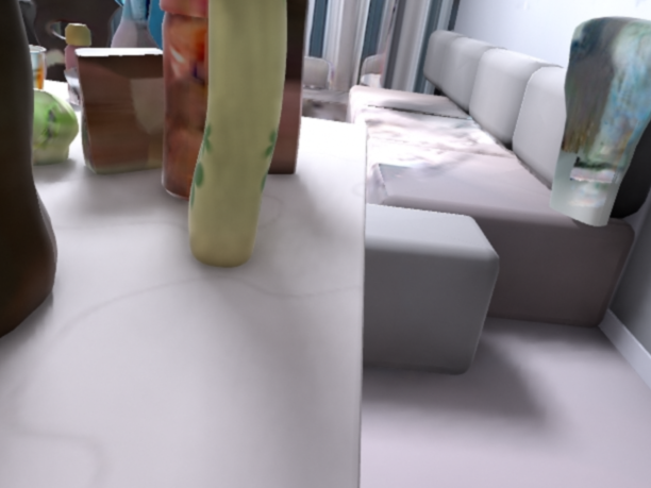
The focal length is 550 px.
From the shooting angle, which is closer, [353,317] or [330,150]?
[353,317]

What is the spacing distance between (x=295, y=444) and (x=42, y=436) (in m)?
0.113

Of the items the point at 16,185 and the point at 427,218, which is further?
the point at 427,218

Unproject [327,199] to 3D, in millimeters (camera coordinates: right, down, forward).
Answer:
(2, -46, 576)

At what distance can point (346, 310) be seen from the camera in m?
0.378

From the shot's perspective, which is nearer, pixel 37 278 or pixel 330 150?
pixel 37 278

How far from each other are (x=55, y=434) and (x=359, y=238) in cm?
30.0

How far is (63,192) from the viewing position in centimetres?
50.3

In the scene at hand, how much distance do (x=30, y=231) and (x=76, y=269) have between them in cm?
6.5

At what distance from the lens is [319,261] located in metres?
0.442

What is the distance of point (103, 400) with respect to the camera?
272 millimetres

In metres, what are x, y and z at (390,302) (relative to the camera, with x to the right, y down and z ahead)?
(0.175, 0.156, 1.479)

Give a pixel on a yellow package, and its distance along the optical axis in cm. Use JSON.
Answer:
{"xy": [226, 165], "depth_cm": 37.6}

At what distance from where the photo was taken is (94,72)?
0.512m

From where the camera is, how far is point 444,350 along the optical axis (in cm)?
154.3

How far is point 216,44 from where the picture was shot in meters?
0.348

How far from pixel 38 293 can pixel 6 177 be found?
0.242 ft

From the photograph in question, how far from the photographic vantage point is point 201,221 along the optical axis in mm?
399
